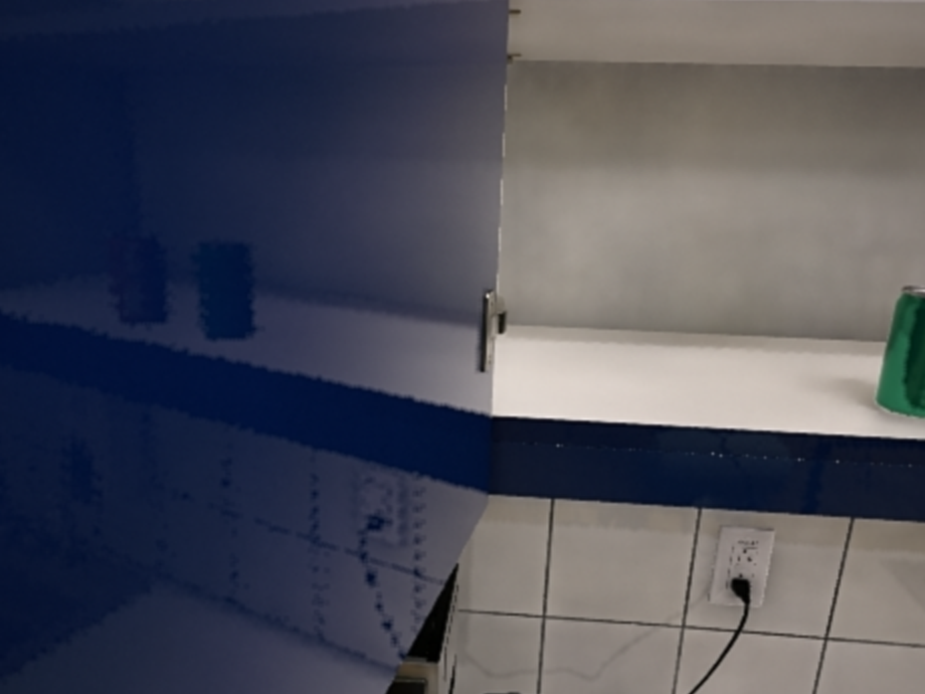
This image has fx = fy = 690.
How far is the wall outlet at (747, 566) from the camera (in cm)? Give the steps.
Real size ≈ 7.5 cm
Endpoints: (713, 561), (768, 570)
Size in the image = √((768 − 713)² + (570 − 561)²) = 56 px
Depth = focal length × real size / size in the image = 690 × 7.5 / 56 = 92.4 cm
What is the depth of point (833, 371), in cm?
71.2
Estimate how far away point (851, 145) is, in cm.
77.5
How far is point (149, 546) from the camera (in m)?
0.176
